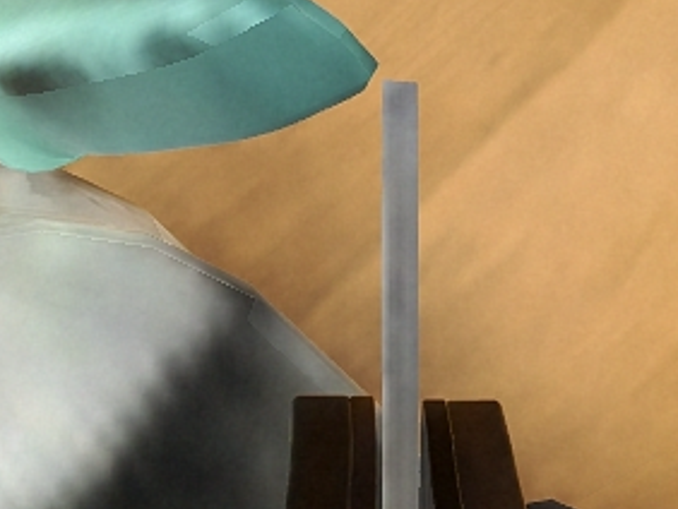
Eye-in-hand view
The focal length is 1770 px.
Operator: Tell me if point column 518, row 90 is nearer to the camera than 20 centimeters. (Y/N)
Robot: N
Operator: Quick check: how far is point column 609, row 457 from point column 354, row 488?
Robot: It comes to 17.5 centimeters.
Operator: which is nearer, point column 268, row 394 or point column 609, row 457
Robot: point column 268, row 394
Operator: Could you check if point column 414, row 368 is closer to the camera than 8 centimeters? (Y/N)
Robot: N
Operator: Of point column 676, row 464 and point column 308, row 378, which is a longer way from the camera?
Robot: I'd go with point column 676, row 464.
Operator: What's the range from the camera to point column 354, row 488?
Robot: Depth: 13.7 centimeters.
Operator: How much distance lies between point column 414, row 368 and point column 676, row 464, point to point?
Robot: About 19.5 centimeters apart.
